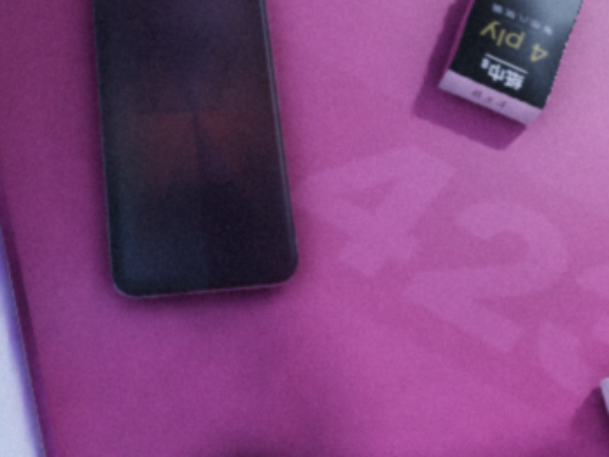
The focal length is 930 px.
[request] Calculate the distance from the black phone at 161,18 to the black tissue pack at 511,34.
[reply] about 15.6 cm
[request] Give me the range from the camera to the point at 223,154.
[reply] about 39.3 cm
[request] What's the camera depth reading for the point at 161,239?
[reply] about 37.8 cm
